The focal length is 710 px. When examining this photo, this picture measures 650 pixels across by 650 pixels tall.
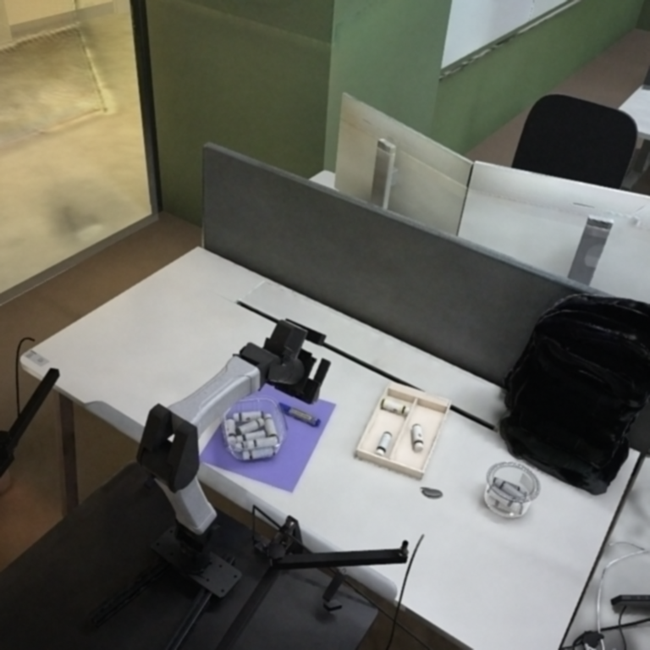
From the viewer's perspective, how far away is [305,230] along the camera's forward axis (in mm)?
2216

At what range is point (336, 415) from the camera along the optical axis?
1941 millimetres

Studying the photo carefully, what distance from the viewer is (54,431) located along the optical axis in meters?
2.76

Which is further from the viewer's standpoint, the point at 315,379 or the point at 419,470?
the point at 419,470

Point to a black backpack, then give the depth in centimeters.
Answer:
[564, 363], 173.3 centimeters

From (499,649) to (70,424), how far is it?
1453 millimetres

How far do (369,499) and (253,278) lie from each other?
0.96 meters

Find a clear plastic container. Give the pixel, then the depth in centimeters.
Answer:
(250, 426), 179.4 centimeters

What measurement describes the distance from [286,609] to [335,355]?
2.771 ft

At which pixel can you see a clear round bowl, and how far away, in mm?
(493, 501), 1709 mm

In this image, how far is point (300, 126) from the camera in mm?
3241

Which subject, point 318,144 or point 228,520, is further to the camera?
point 318,144

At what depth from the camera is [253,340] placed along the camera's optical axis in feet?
7.09

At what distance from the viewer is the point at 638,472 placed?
1.86 meters

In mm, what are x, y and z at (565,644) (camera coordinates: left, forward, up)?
(-500, 1479, -664)

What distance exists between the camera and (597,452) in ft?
5.78

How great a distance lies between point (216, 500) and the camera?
100.98 inches

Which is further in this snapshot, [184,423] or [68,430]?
[68,430]

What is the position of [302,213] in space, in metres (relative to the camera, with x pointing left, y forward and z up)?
(0.069, 2.189, 0.342)

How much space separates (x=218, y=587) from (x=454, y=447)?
73.9 cm
